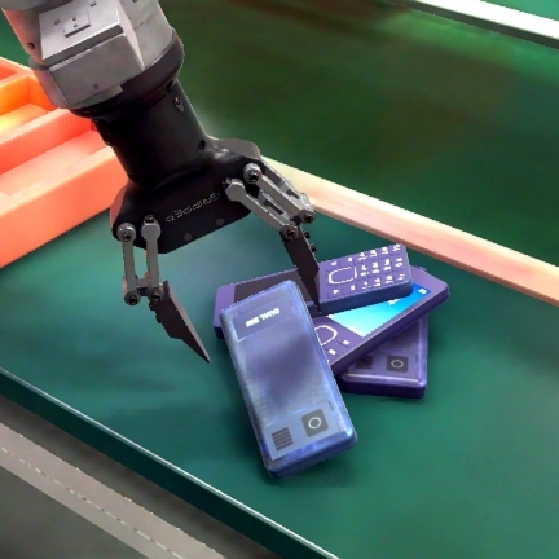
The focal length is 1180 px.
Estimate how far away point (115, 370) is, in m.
0.762
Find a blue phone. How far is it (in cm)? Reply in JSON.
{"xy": [294, 377], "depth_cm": 70.8}
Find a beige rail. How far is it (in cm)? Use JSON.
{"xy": [524, 280], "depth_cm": 83.9}
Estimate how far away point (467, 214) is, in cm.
93.0
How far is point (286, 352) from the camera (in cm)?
72.2
